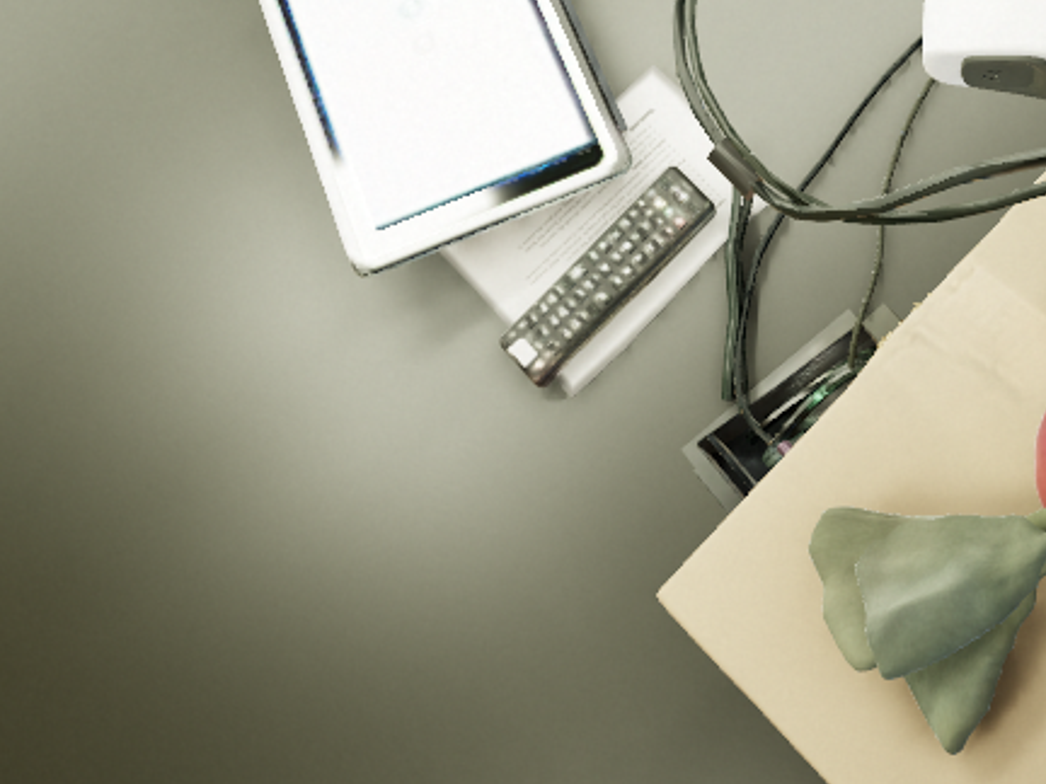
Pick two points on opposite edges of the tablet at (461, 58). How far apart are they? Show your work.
Real size ~ 20.4 cm
Opposite edges: (302, 122), (576, 13)
Size in the image = sqrt((576 - 302)**2 + (122 - 13)**2) = 295 px
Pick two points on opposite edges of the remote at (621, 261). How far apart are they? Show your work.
Real size ~ 16.6 cm
Opposite edges: (518, 365), (697, 186)
Size in the image = sqrt((697 - 518)**2 + (365 - 186)**2) = 253 px
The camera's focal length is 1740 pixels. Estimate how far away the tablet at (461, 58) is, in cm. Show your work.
Distance = focal length * real size / size in the image = 1740 * 20.4 / 295 = 120.3 cm
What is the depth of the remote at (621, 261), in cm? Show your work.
Distance = focal length * real size / size in the image = 1740 * 16.6 / 253 = 114.2 cm
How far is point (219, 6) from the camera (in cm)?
134.8
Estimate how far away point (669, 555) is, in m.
1.091
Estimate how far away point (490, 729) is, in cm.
108.8
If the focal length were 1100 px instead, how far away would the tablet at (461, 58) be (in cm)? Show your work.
Distance = focal length * real size / size in the image = 1100 * 20.4 / 295 = 76.1 cm
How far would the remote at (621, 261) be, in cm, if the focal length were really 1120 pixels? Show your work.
Distance = focal length * real size / size in the image = 1120 * 16.6 / 253 = 73.5 cm
